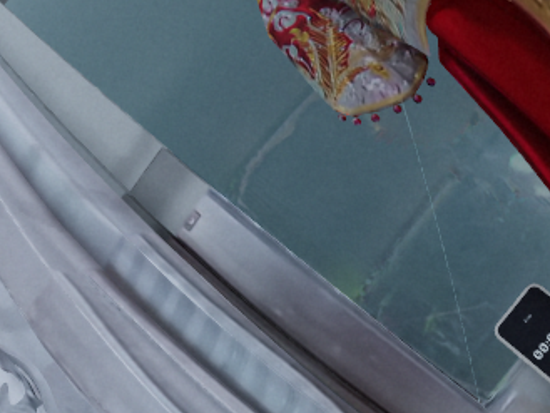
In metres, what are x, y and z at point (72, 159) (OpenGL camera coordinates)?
(-0.257, 0.066, -0.496)

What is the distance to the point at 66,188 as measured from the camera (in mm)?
442

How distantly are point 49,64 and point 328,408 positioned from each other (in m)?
0.695

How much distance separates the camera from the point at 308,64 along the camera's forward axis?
381 millimetres

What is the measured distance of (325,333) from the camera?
44.2cm

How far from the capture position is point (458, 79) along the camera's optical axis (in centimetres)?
28.1

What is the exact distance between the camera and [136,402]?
30.3 cm

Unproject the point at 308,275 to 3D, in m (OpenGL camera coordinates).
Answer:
(0.037, -0.076, -0.461)

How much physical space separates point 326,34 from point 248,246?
24.9cm

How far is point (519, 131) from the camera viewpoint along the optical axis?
24.5cm

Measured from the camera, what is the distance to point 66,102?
616mm

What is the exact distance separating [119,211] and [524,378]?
1.615 feet

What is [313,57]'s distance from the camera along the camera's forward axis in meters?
0.373

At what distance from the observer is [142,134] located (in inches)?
22.00

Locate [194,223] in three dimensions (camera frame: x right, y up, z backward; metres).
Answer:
(-0.099, -0.018, -0.513)
